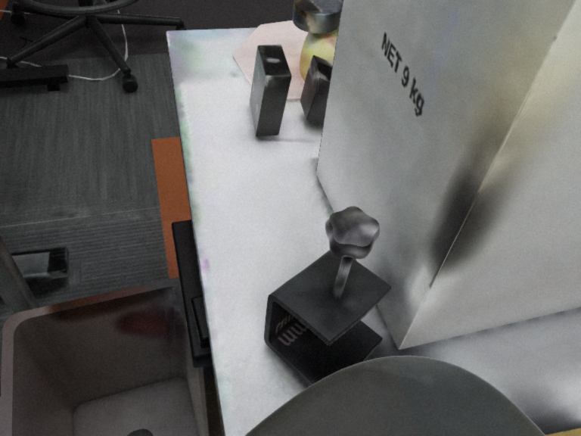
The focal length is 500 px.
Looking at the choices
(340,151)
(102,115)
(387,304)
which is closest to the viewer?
(387,304)

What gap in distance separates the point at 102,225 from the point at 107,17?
3.072 feet

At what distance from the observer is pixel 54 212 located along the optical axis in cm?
137.3

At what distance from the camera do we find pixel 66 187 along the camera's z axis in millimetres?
1438

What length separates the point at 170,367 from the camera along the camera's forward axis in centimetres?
106.0

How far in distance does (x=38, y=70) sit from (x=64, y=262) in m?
0.853

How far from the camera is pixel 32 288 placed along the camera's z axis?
1.211 metres

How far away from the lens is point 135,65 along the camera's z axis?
187.2 centimetres

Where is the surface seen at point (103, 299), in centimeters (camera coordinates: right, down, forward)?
(-31.5, 13.7, 84.1)

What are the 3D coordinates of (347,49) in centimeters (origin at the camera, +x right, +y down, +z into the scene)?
(5.1, -15.1, 44.7)

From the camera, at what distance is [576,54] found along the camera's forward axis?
0.237m

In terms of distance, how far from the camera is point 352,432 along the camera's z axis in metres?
0.230

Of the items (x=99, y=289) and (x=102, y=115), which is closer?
(x=99, y=289)

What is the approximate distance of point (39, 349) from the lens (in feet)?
2.834

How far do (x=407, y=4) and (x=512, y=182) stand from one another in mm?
141

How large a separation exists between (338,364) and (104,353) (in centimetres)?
66.1
